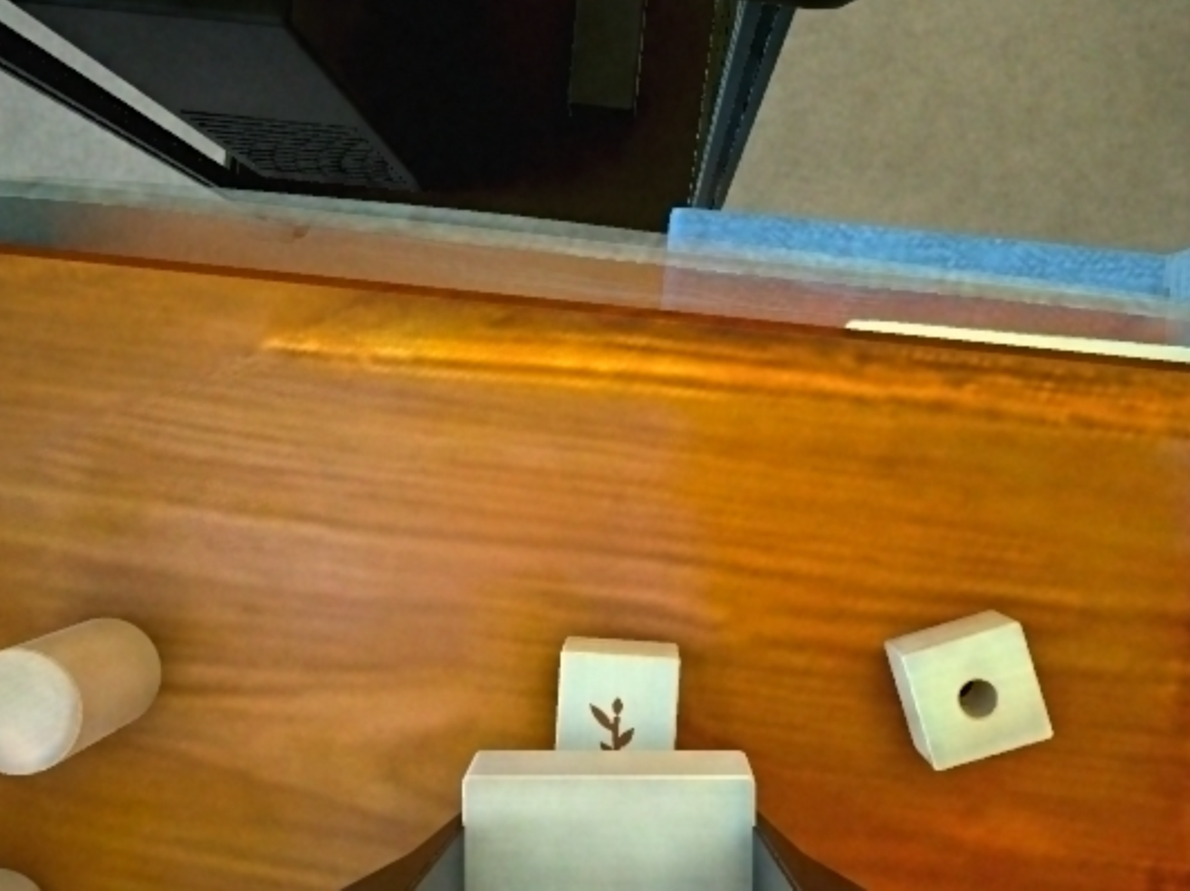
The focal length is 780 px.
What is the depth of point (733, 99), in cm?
38.5
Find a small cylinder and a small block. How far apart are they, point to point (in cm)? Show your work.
Small cylinder: at (112, 666), depth ≈ 19.3 cm
Small block: at (963, 653), depth ≈ 19.3 cm
Difference in the image plane ≈ 20.9 cm
Depth difference = 19.3 - 19.3 = 0.0 cm
Distance = √(difference in the image plane² + depth difference²) = √(20.9² + 0.0²) = 20.9 cm
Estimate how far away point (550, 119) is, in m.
0.72
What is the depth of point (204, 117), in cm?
58.3
